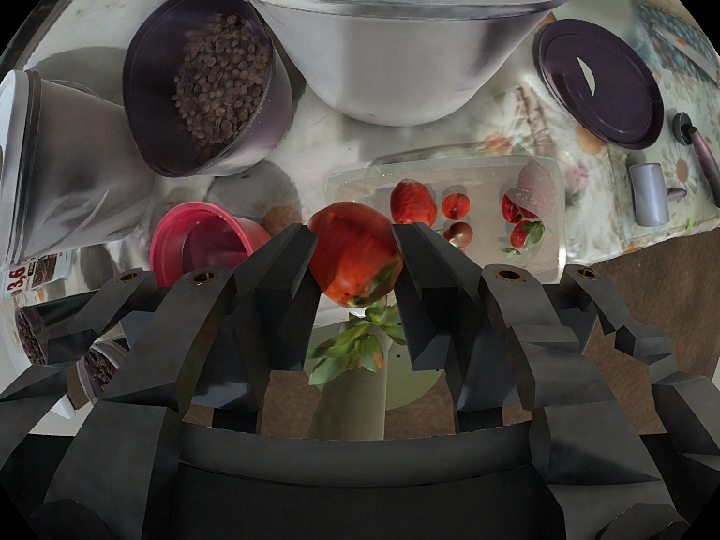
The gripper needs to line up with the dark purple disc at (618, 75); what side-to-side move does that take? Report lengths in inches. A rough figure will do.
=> 11 right
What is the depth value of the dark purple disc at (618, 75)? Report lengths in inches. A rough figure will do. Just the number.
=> 7
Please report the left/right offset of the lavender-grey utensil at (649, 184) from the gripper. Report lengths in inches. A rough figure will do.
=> 11 right
